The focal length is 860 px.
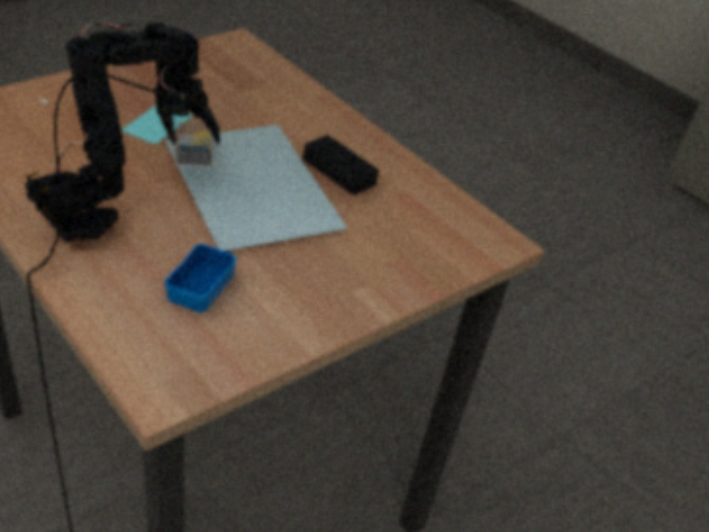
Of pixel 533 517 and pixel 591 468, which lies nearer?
pixel 533 517

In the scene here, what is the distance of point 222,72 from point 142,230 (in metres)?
0.483

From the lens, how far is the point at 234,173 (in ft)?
4.417

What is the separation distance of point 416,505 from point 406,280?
26.26 inches

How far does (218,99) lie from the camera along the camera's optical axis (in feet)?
4.989

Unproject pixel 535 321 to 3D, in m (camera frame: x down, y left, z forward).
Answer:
(0.149, -0.473, 2.324)

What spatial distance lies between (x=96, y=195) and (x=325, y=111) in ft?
1.636

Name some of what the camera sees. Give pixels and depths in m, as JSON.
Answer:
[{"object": "pale blue-grey board", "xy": [236, 199], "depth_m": 1.297}, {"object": "blue rectangular bin", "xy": [193, 274], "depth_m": 1.157}, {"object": "black box", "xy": [340, 166], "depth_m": 1.354}]

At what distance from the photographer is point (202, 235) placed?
1.229m

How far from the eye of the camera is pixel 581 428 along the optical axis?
2.054 metres

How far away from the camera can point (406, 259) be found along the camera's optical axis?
124.7cm

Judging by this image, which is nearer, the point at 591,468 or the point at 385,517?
the point at 385,517

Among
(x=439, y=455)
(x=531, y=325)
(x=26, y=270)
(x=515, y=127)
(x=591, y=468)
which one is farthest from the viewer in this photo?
(x=515, y=127)

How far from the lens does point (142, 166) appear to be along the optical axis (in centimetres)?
134.2

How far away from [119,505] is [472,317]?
85.3cm

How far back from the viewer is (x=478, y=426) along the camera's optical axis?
2015 mm

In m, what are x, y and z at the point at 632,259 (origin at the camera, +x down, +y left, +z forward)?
(-0.014, -0.797, 2.588)

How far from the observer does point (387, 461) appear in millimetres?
1899
